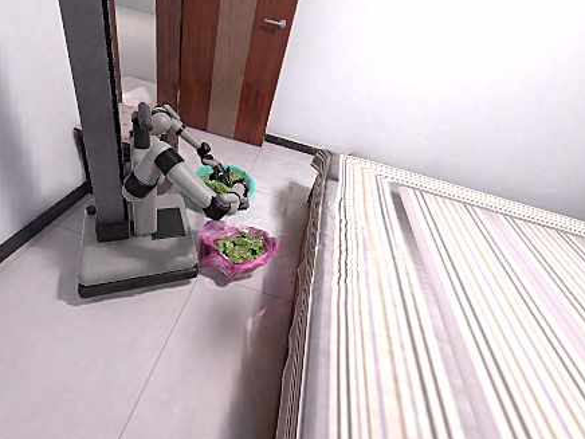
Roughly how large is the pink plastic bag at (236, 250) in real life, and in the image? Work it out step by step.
Physical size ≈ 36.1 cm
Opposite edges: (198, 241), (269, 259)
Apparent size = √((269 - 198)² + (259 - 241)²) = 73 px
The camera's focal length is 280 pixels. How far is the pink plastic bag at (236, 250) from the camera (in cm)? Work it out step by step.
Distance from the camera = focal length × physical size / apparent size = 280 × 36.1 / 73 = 138.5 cm
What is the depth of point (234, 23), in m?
2.100
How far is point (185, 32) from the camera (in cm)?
221.2
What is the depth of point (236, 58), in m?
2.230
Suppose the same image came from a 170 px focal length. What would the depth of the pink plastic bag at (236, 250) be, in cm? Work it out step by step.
Distance from the camera = focal length × physical size / apparent size = 170 × 36.1 / 73 = 84.1 cm
